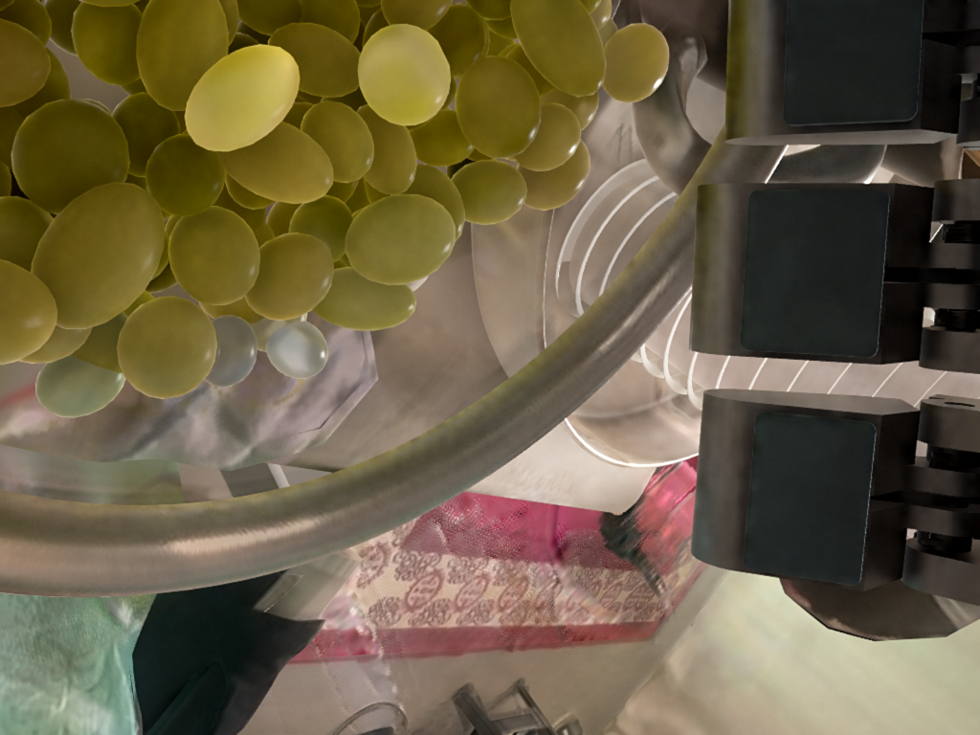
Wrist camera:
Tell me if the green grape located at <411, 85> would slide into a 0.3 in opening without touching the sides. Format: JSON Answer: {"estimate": false}
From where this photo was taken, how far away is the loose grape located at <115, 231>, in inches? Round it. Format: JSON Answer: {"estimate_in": 6}
